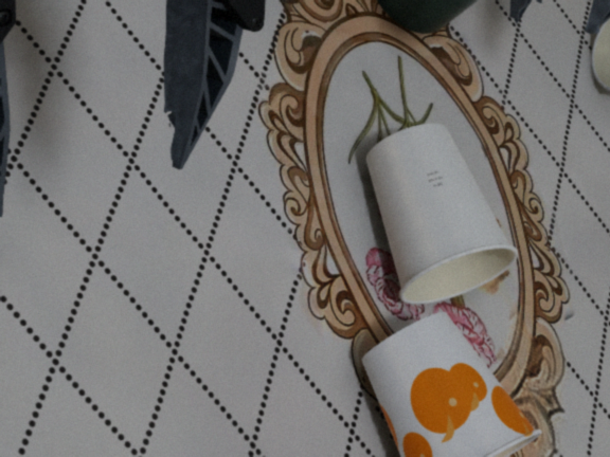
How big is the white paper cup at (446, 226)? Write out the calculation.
Physical span ≈ 10.7 cm
Opposite edges: (422, 125), (463, 293)
Span in the image = √((463 − 422)² + (293 − 125)²) = 173 px
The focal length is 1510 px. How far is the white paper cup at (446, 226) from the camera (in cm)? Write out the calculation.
Depth = focal length × physical span / span in the image = 1510 × 10.7 / 173 = 93.4 cm
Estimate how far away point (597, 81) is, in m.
1.091
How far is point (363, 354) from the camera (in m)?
0.859
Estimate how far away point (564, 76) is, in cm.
107.8
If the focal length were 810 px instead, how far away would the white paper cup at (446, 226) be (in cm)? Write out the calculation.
Depth = focal length × physical span / span in the image = 810 × 10.7 / 173 = 50.1 cm
